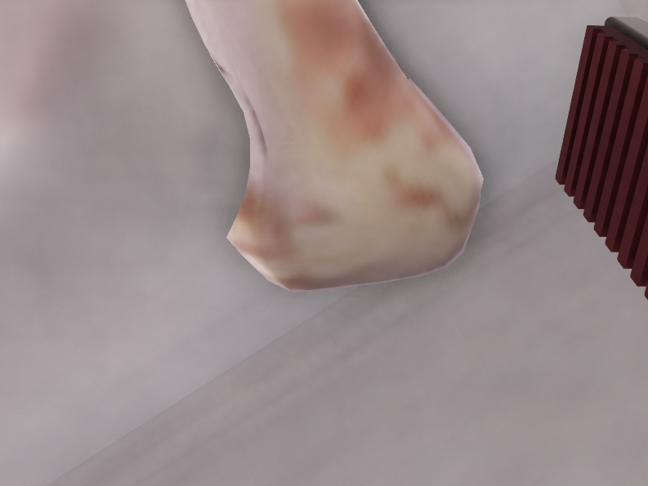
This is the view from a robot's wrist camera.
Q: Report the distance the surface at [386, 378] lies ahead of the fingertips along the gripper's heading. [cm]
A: 2.5cm
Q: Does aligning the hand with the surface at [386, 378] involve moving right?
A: yes
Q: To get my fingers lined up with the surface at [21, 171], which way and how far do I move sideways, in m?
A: left: 0.047m
